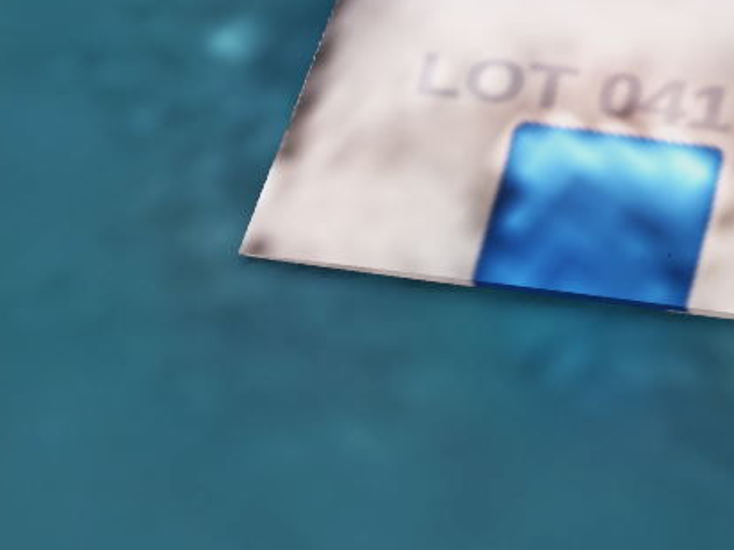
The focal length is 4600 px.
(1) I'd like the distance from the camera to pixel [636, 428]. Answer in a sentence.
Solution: The estimated depth of pixel [636, 428] from the camera is 35.9 cm.
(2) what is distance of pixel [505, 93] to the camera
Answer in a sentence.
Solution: Pixel [505, 93] sits 37.4 cm from the camera.
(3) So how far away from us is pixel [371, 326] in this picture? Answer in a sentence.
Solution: Pixel [371, 326] lies at roughly 36.9 cm from the camera.
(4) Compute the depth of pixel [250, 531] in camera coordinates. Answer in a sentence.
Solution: Pixel [250, 531] has a depth from the camera of 36.1 cm.
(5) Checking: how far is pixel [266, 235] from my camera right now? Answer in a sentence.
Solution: Measured from the camera, pixel [266, 235] is 37.5 cm away.
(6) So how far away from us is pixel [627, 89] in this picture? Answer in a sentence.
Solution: Pixel [627, 89] sits 37.1 cm from the camera.
